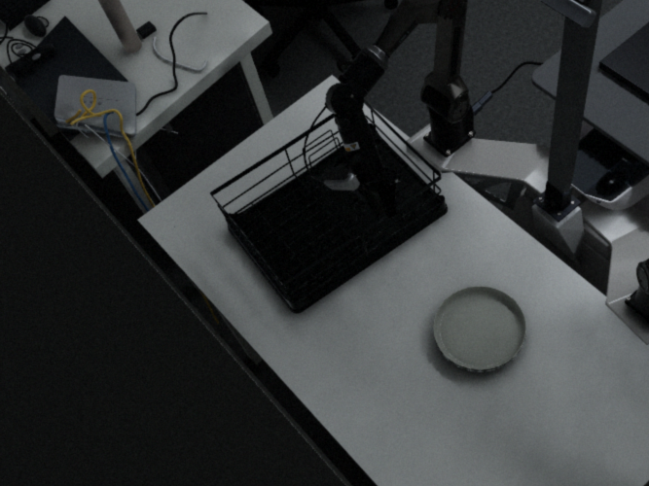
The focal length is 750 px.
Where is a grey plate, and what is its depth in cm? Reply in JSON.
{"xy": [490, 322], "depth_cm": 151.7}
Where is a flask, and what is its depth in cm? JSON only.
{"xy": [119, 26], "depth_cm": 190.2}
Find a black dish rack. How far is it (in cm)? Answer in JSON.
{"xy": [247, 171], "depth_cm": 161.9}
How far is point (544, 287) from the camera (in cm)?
155.0
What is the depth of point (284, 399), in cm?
233.4
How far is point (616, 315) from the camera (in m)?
1.503
